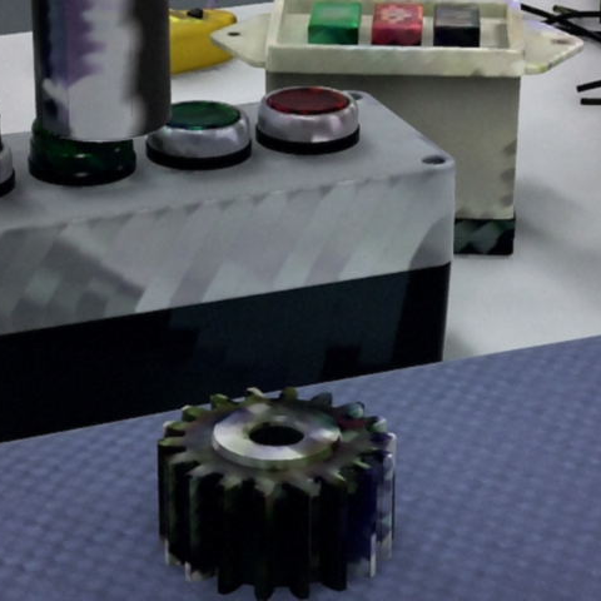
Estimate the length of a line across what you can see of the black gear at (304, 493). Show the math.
Actual span ≈ 4.9 cm
Opposite edges: (157, 493), (394, 493)
Apparent span = 394 - 157 = 237 px
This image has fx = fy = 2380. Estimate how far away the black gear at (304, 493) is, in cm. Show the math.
Depth = focal length * actual span / apparent span = 2380 * 4.9 / 237 = 49.2 cm
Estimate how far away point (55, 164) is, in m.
0.648
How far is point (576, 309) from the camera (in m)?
0.734
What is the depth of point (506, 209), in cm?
76.4
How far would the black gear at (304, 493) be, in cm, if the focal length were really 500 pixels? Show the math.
Depth = focal length * actual span / apparent span = 500 * 4.9 / 237 = 10.3 cm
